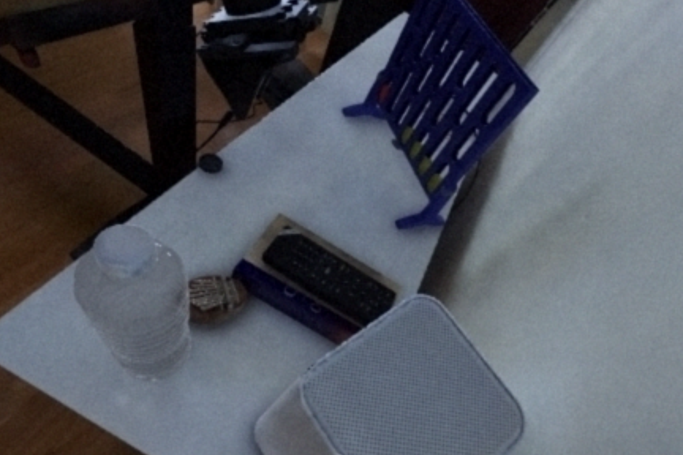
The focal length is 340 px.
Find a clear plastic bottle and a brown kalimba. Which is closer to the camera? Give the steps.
Clear plastic bottle: pixel (147, 324), depth ≈ 20.9 cm
Brown kalimba: pixel (223, 302), depth ≈ 36.8 cm
Compare the depths: 20.9 < 36.8
Closer to the camera: clear plastic bottle
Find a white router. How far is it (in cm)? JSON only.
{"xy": [408, 424], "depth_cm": 18.8}
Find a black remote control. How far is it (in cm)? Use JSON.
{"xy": [286, 253], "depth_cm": 39.1}
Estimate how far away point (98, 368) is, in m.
0.320
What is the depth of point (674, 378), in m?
0.167
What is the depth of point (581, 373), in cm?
21.9
